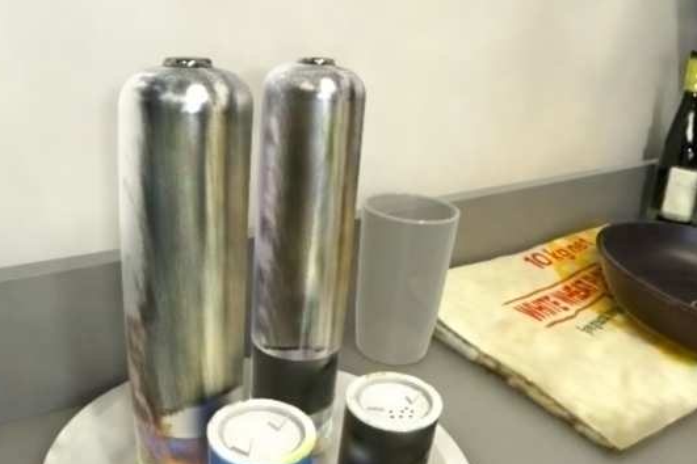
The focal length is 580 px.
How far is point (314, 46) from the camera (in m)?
0.397
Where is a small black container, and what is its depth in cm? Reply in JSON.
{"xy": [406, 424], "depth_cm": 21.2}
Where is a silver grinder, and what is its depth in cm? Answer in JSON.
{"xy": [194, 112], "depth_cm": 18.4}
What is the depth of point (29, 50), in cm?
28.4
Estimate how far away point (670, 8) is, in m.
0.788
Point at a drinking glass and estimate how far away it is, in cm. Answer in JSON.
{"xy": [418, 226], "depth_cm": 38.0}
